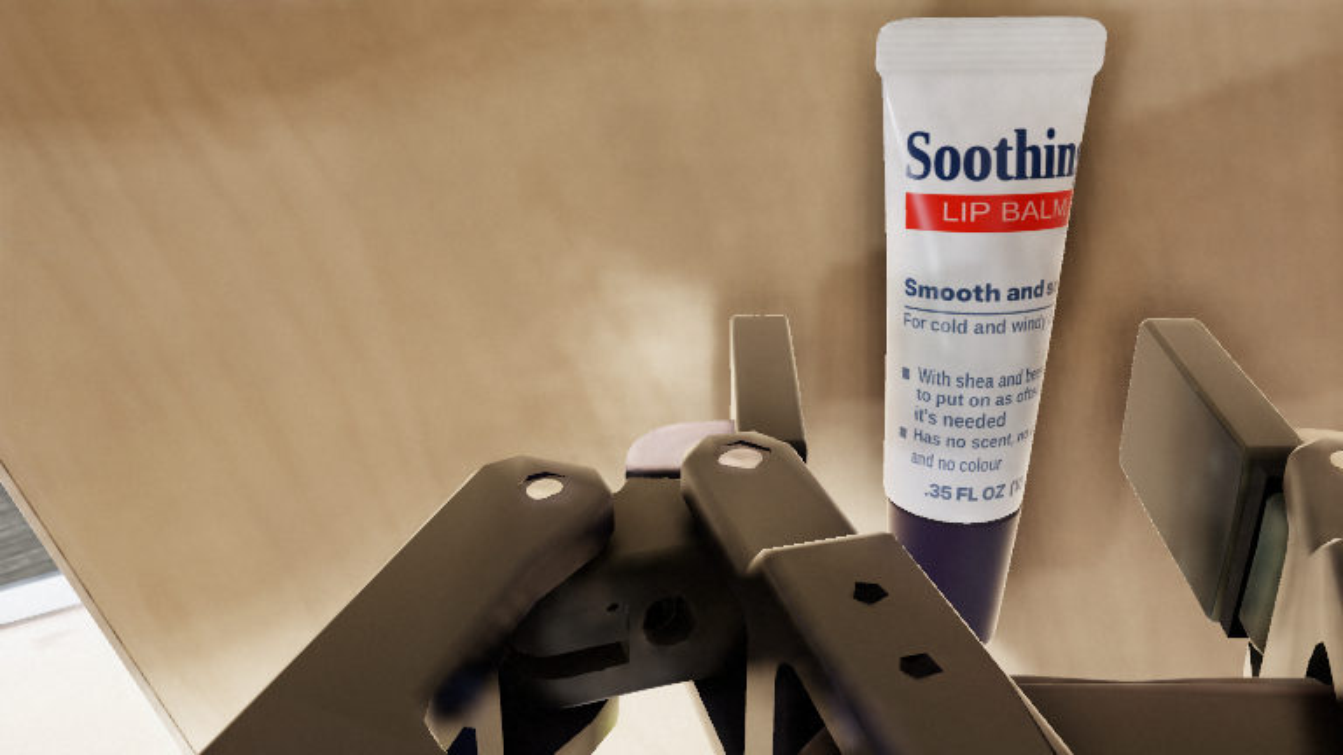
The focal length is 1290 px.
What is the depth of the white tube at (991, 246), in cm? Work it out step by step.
True size: about 6.3 cm
Endpoints: (991, 17), (991, 520)
Size in pixels = 520 - 17 = 503 px
Distance = focal length * true size / size in pixels = 1290 * 6.3 / 503 = 16.2 cm
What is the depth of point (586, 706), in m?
0.125
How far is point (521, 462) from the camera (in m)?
0.123
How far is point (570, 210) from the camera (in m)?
0.170
